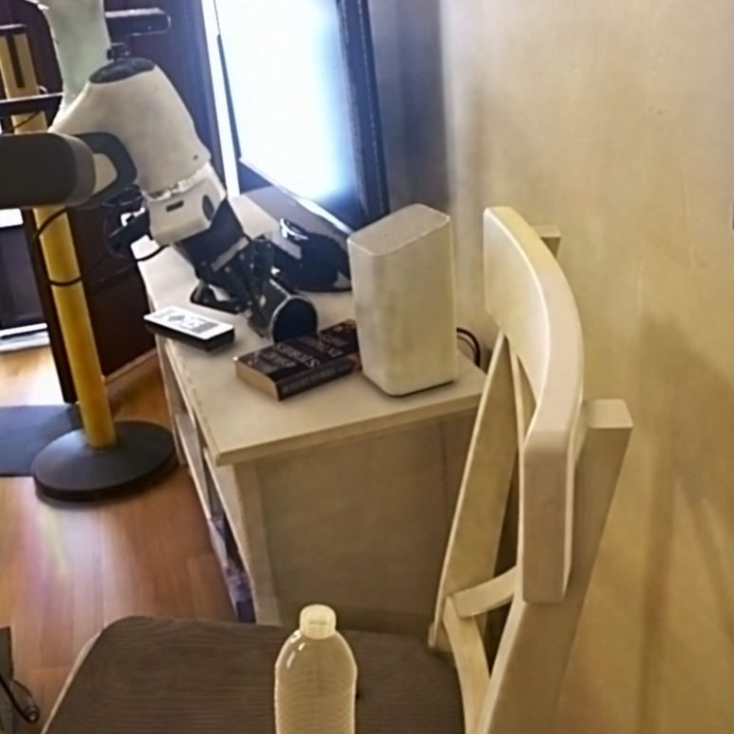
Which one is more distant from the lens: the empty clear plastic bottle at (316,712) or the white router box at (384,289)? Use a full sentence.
Of the empty clear plastic bottle at (316,712) and the white router box at (384,289), the one farther from the camera is the white router box.

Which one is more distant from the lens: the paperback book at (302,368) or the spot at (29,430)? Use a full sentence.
Of the paperback book at (302,368) and the spot at (29,430), the one farther from the camera is the spot at (29,430).

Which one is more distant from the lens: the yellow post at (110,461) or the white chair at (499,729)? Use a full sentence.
Of the yellow post at (110,461) and the white chair at (499,729), the one farther from the camera is the yellow post.

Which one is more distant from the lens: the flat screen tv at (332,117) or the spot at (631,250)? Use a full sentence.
Of the flat screen tv at (332,117) and the spot at (631,250), the one farther from the camera is the flat screen tv at (332,117).

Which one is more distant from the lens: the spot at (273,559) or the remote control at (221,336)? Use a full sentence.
Of the spot at (273,559) and the remote control at (221,336), the one farther from the camera is the remote control at (221,336).

